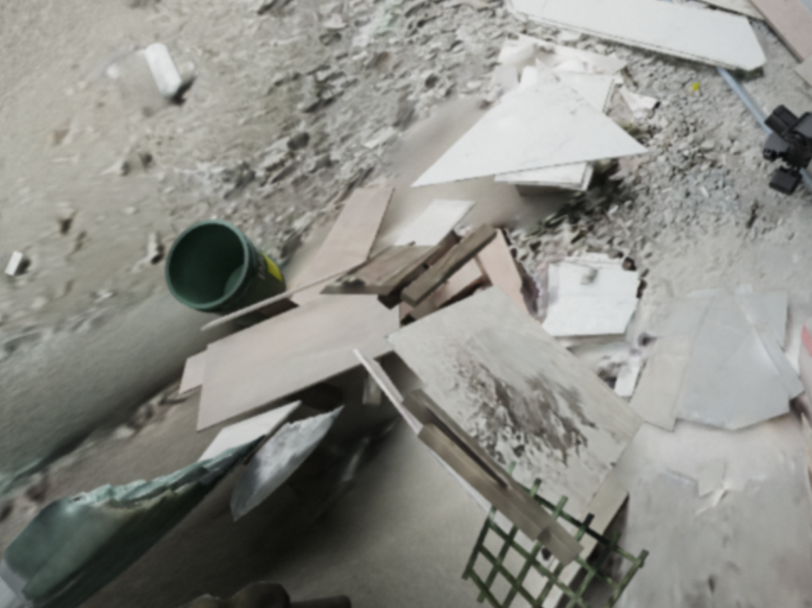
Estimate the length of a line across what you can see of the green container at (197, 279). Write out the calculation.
Actual size ≈ 27.3 cm
Edges: (167, 287), (259, 250)
Size in pixels = √((259 - 167)² + (287 - 250)²) = 99 px
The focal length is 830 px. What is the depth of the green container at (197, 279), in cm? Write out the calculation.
Depth = focal length × actual size / size in pixels = 830 × 27.3 / 99 = 228.9 cm
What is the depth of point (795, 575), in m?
1.98
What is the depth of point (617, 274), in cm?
222.0
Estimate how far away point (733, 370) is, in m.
2.08
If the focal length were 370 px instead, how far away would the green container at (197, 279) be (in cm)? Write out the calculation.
Depth = focal length × actual size / size in pixels = 370 × 27.3 / 99 = 102.0 cm
